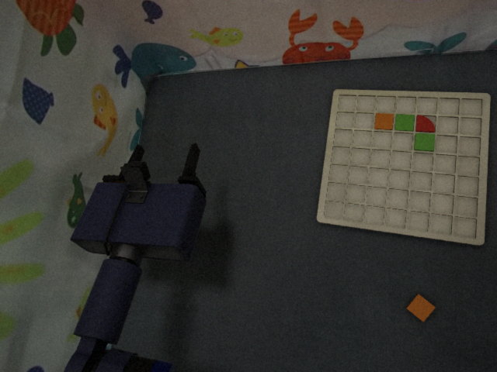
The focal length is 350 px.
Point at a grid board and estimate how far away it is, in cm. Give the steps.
Position in the image: (456, 176)
Opposite edges: (400, 234), (407, 90)
Size in the image = √((407 - 400)² + (234 - 90)²) = 144 px
Physical size ≈ 22.6 cm
Distance from the camera = focal length · physical size / size in the image = 350 · 22.6 / 144 = 54.9 cm
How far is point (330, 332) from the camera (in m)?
0.52
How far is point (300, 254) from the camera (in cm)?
55.3
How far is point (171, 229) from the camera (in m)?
0.40
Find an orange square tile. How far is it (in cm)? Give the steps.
Position in the image: (415, 306)
Opposite edges: (414, 315), (426, 300)
Size in the image = √((426 - 414)² + (315 - 300)²) = 19 px
Physical size ≈ 2.5 cm
Distance from the camera = focal length · physical size / size in the image = 350 · 2.5 / 19 = 46.1 cm
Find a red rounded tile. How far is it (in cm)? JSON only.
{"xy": [422, 122], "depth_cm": 53.4}
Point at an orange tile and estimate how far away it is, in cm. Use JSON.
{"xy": [384, 121], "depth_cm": 55.1}
